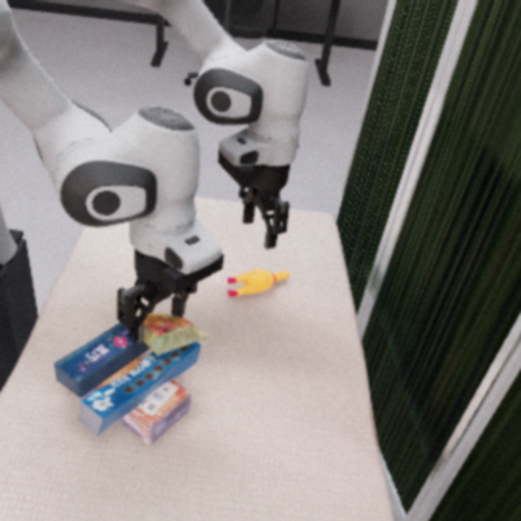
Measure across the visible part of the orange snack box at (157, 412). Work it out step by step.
Real size ≈ 10.4 cm
Edge pixels: (133, 433), (186, 389)
Size in pixels = √((186 − 133)² + (433 − 389)²) = 69 px
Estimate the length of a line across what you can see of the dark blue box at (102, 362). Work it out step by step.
Real size ≈ 6.3 cm
Edge pixels: (88, 342), (111, 375)
Size in pixels = √((111 − 88)² + (375 − 342)²) = 40 px
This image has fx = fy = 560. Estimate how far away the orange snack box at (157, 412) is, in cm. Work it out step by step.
Distance from the camera = focal length × real size ÷ size in pixels = 560 × 10.4 ÷ 69 = 84.4 cm
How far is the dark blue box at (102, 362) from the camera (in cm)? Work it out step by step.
Distance from the camera = focal length × real size ÷ size in pixels = 560 × 6.3 ÷ 40 = 88.2 cm
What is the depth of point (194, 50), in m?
0.938
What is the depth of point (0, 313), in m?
1.170
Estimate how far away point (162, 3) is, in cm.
86.4
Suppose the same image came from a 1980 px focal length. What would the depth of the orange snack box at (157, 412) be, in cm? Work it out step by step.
Distance from the camera = focal length × real size ÷ size in pixels = 1980 × 10.4 ÷ 69 = 298.4 cm
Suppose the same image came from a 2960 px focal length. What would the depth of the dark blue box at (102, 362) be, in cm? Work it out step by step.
Distance from the camera = focal length × real size ÷ size in pixels = 2960 × 6.3 ÷ 40 = 466.2 cm
